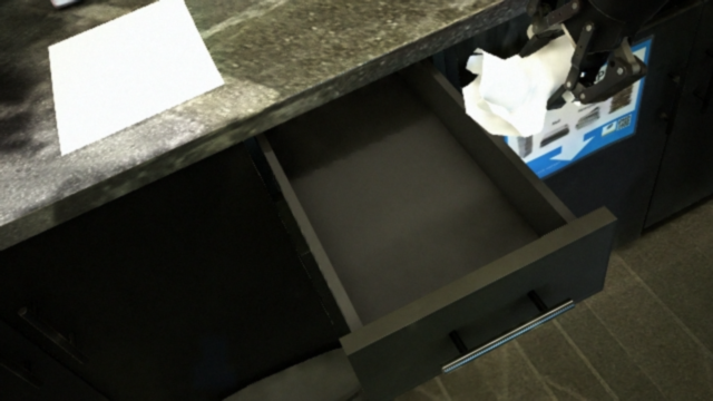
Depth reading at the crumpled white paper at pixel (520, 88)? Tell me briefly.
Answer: 57 cm or so.
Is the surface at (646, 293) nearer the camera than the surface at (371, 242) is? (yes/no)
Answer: no
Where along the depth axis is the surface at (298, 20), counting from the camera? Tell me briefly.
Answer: 87 cm, roughly.
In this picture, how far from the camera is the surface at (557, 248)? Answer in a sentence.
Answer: It's 61 cm away.
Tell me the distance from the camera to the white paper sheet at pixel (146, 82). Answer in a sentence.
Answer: The white paper sheet at pixel (146, 82) sits about 85 cm away.
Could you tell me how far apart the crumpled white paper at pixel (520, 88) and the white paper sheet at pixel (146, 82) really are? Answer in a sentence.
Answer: They're about 53 cm apart.
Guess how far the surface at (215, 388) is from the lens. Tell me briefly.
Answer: Depth: 118 cm.
